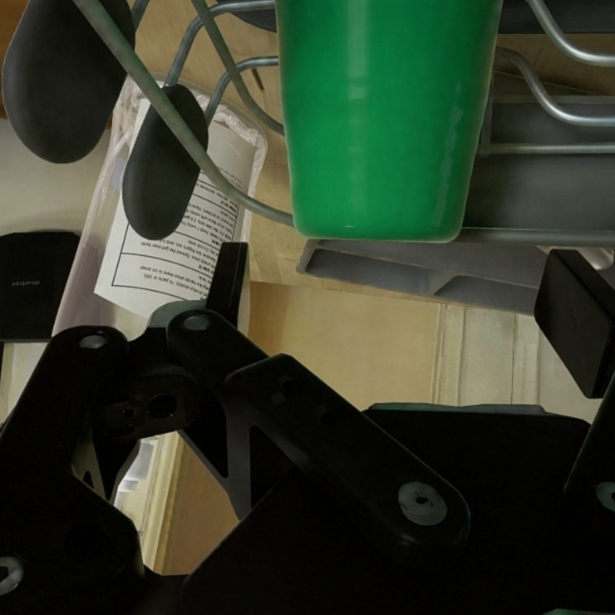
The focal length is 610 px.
depth to the spot at (524, 292): 55 centimeters.
the dish drying rack at (54, 118) z-depth: 16 centimeters.
more distant of the spot at (233, 498) / the spot at (461, 522): The spot at (233, 498).
the spot at (86, 361) distance from lens: 10 centimeters.
viewer distance to the spot at (598, 530): 7 centimeters.
the spot at (366, 595) depth (from camera): 7 centimeters.
measured depth of the spot at (579, 587): 7 centimeters.
